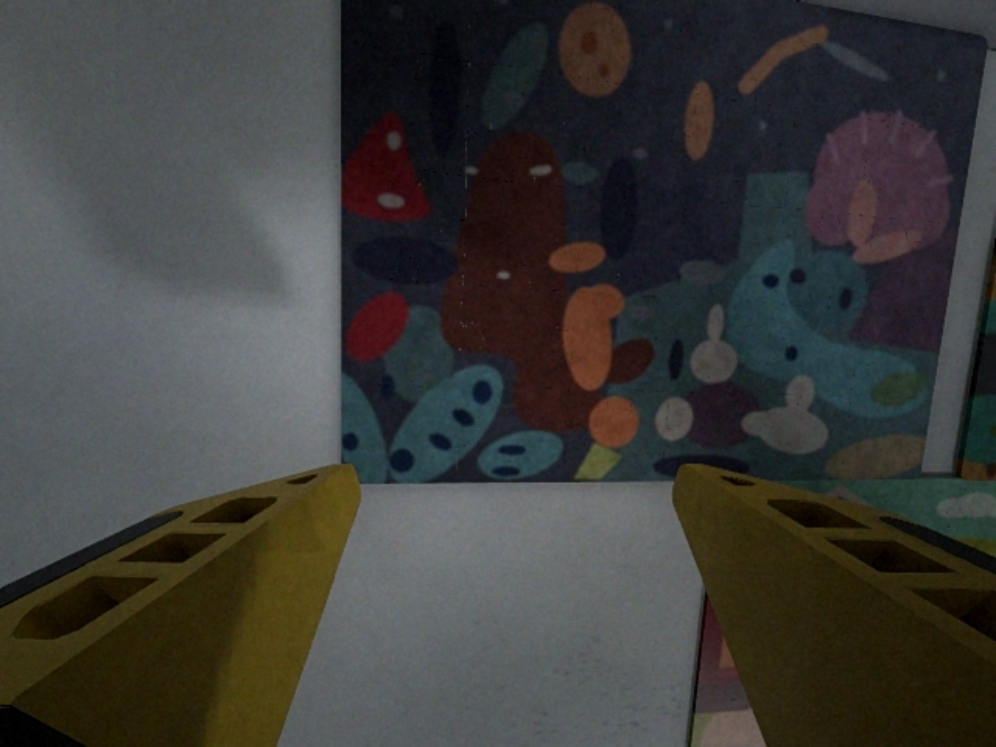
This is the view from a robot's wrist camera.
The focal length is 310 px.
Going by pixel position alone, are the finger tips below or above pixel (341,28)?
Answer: below
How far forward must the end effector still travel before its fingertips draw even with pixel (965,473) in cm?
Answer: roughly 7.3 cm
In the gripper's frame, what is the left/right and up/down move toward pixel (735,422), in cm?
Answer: 11.5 cm to the right; 2.6 cm down
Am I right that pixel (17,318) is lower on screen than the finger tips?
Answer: no
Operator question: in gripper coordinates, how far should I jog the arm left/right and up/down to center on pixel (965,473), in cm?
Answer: 26.1 cm to the right; 6.4 cm down
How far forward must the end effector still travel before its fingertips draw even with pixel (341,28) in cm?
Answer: roughly 10.6 cm
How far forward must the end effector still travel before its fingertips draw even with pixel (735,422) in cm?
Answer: roughly 6.7 cm
